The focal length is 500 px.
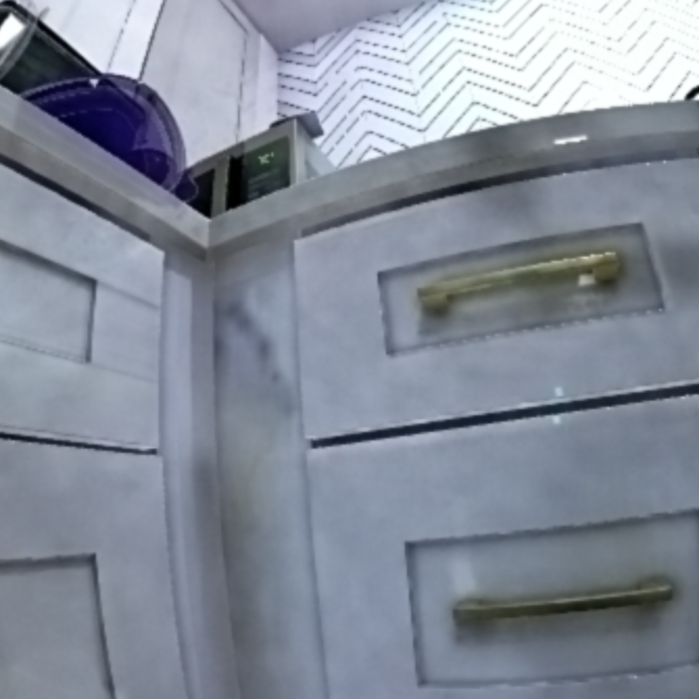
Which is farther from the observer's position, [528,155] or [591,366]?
[528,155]

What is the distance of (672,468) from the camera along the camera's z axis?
0.278 meters

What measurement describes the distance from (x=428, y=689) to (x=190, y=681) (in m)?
0.202

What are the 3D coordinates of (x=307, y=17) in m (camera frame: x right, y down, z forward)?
(-0.152, -1.156, 1.466)

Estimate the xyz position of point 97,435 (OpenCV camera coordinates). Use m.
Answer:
(-0.181, 0.054, 0.321)

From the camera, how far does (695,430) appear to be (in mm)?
278

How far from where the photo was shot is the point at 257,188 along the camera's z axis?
30.17 inches

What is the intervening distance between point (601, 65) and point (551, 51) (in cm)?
14.9

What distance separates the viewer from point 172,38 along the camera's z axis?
1.007m

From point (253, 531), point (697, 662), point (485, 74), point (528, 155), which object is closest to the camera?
point (697, 662)

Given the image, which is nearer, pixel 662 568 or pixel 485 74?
pixel 662 568

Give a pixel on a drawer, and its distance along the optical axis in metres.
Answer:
[608, 311], 0.329 metres

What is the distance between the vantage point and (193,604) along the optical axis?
372 millimetres

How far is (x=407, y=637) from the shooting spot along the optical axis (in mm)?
315

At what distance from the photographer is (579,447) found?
0.308 metres

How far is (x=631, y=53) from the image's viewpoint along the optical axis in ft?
3.533

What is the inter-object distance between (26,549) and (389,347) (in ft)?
0.976

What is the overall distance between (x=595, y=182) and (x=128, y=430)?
41.2 cm
